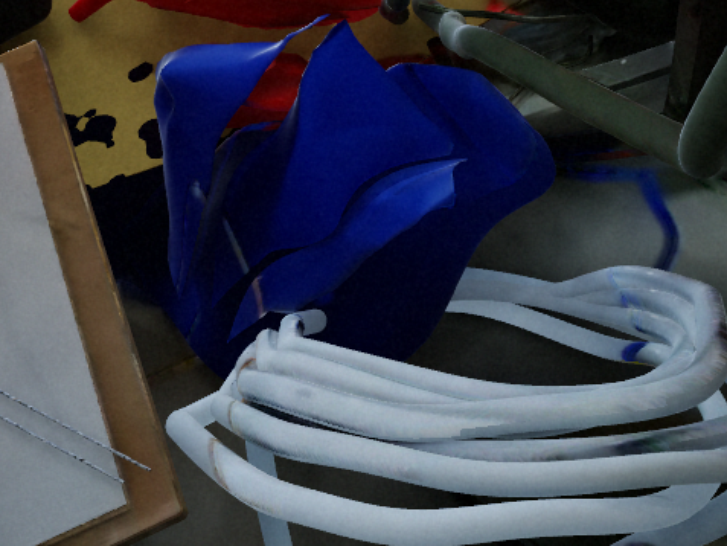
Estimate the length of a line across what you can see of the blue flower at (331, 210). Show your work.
True size ≈ 29.2 cm
Endpoints: (155, 68), (447, 304)
Size in pixels = √((447 − 155)² + (304 − 68)²) = 375 px
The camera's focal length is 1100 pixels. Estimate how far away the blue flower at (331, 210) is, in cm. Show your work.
Distance from the camera = focal length × true size ÷ size in pixels = 1100 × 29.2 ÷ 375 = 85.7 cm
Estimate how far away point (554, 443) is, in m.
0.634
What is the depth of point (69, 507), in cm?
61.2
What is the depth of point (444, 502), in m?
0.890
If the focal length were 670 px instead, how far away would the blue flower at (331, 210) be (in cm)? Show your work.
Distance from the camera = focal length × true size ÷ size in pixels = 670 × 29.2 ÷ 375 = 52.2 cm
